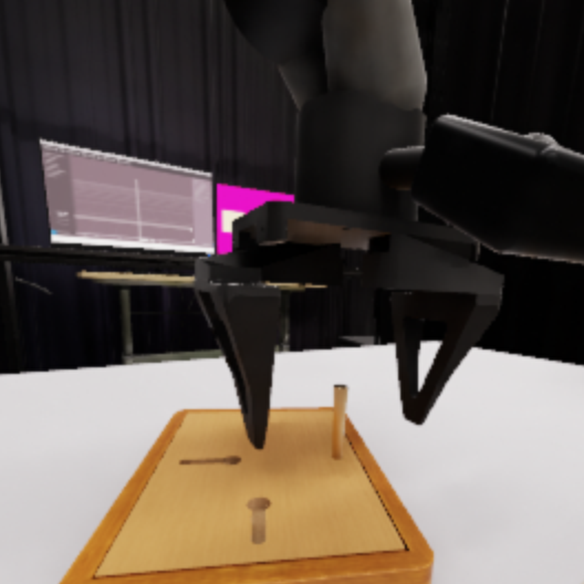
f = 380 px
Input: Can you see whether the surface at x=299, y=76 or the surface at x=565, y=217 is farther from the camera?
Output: surface at x=299, y=76
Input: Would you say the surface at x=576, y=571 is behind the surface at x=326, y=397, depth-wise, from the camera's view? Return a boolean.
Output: False
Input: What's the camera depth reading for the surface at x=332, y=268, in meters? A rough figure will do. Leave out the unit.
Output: 0.20
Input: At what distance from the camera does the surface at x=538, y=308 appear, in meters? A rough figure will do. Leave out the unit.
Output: 1.41
